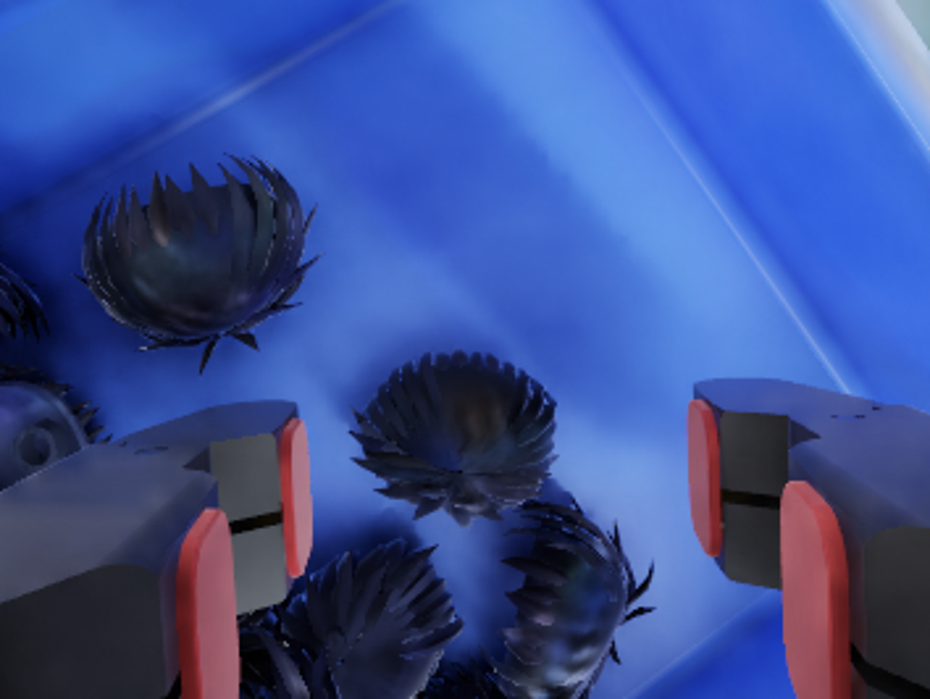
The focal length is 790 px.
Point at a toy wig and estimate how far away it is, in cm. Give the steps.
Position in the image: (492, 413)
Edge pixels: (391, 499), (530, 376)
Size in pixels = sqrt((530 - 391)^2 + (499 - 376)^2) = 186 px
Actual size: about 5.3 cm
Distance = focal length * actual size / size in pixels = 790 * 5.3 / 186 = 22.5 cm
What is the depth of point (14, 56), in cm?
18.4
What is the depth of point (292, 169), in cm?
25.5
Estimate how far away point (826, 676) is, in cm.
10.6
